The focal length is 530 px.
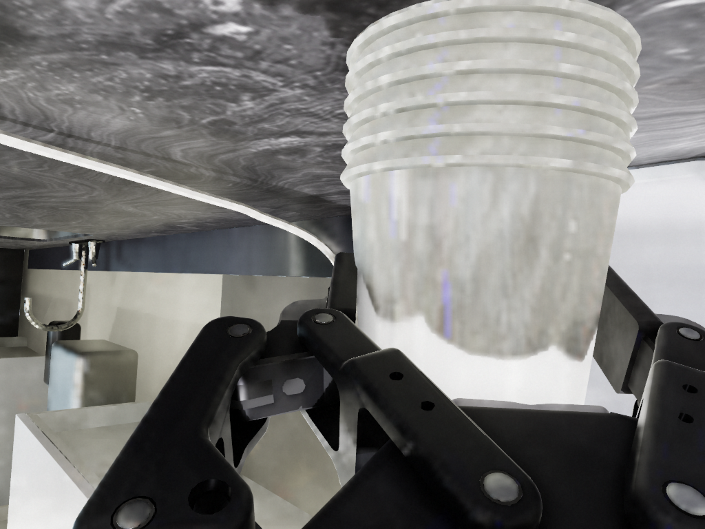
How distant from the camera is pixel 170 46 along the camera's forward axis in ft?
0.87

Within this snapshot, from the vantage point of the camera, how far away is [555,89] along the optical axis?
4.60 inches

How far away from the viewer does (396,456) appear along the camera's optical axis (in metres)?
0.09

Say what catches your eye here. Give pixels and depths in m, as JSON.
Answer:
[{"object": "white power cord", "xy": [253, 213], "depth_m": 0.564}]

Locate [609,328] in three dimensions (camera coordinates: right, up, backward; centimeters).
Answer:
(6.9, -1.7, -14.1)

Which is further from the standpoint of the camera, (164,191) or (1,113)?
(164,191)

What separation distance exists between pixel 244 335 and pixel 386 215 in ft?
0.15

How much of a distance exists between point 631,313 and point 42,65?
12.62 inches

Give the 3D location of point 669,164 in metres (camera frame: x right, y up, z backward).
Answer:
(0.257, 0.081, -0.428)

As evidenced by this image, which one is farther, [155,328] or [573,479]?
[155,328]

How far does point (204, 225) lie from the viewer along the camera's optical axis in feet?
3.68

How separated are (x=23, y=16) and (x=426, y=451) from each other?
269mm

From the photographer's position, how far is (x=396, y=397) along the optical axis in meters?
0.09

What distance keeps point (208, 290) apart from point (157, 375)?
37.1 cm

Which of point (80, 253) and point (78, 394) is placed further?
point (80, 253)

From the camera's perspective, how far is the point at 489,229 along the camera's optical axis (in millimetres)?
120

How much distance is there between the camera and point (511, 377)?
4.86 inches

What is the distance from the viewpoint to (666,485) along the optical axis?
0.07m
